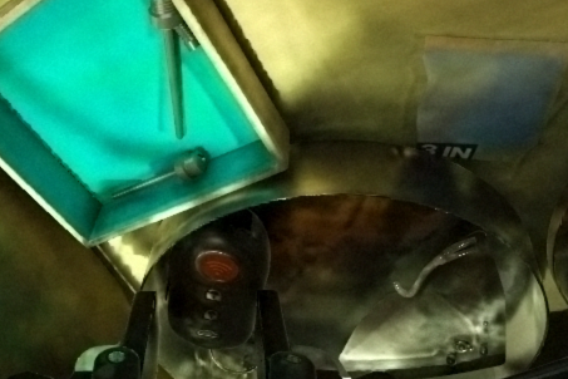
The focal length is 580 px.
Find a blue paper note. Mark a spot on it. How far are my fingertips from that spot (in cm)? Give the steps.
Where the fingertips would meet: at (207, 313), depth ≈ 19.0 cm
Blue paper note: at (498, 82), depth ≈ 14.1 cm
Ahead = object depth − fingertip depth = 14.1 − 19.0 = -4.9 cm
Right of the fingertips ≈ 7.1 cm
Down from the fingertips ≈ -6.2 cm
Straight-line distance = √(ahead² + right² + down²) = √((-4.9)² + 7.1² + (-6.2)²) = 10.6 cm
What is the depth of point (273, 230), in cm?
19.0
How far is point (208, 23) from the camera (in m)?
0.13
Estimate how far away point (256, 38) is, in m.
0.14
